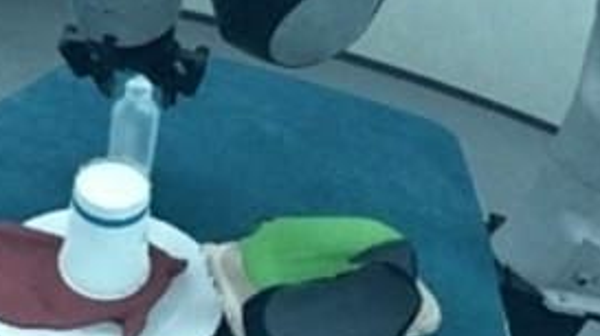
the white paper cup at <108, 220>_width:
6 centimeters
range to the white paper cup at <108, 220>:
35 centimeters
depth at the dark red cloth at <18, 284>:
41 centimeters
approx. length of the white paper cup at <108, 220>:
10 centimeters
